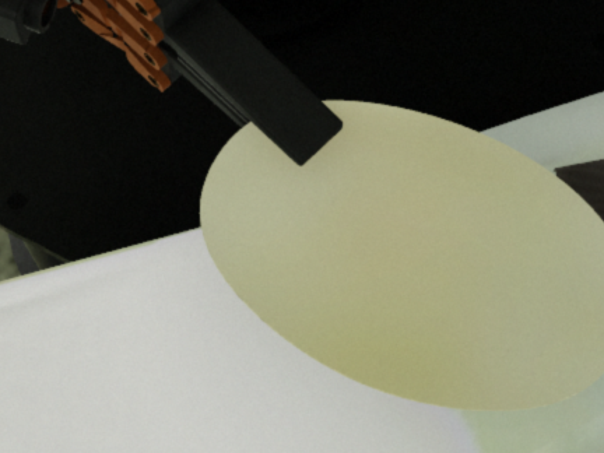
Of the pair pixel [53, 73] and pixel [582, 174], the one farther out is pixel [53, 73].
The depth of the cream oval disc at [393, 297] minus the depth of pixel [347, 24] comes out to -50cm.
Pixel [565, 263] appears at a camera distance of 50cm.
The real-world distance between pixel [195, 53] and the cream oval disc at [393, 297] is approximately 11cm.
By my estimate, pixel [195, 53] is 51cm from the camera.
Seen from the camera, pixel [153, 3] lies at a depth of 49cm.
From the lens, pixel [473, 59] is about 98cm away.
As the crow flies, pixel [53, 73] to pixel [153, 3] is 51cm.
